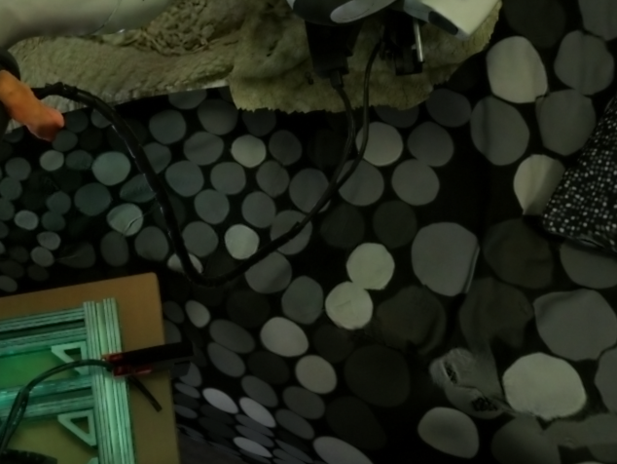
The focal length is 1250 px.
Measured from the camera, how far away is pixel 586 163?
1418 mm

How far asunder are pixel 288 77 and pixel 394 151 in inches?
7.45

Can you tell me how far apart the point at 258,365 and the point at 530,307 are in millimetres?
336

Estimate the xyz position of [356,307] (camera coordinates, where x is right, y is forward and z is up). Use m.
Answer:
(0.056, 1.450, -0.087)

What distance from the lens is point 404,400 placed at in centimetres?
147.7

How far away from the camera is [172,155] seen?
1.459 meters

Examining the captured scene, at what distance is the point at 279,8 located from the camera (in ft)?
4.308

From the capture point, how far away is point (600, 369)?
1.415m

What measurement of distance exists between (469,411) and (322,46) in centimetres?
53.0

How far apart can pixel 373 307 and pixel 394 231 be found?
0.091m

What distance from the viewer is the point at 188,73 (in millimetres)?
1385

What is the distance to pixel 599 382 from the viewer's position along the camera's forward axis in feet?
4.645

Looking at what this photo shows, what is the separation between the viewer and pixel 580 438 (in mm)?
1430

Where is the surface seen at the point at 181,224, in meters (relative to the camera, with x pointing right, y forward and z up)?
(-0.149, 1.461, 0.009)

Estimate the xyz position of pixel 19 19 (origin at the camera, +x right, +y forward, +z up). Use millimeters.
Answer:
(-186, 798, 137)

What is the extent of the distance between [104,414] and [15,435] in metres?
0.110

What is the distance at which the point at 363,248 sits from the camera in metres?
1.445
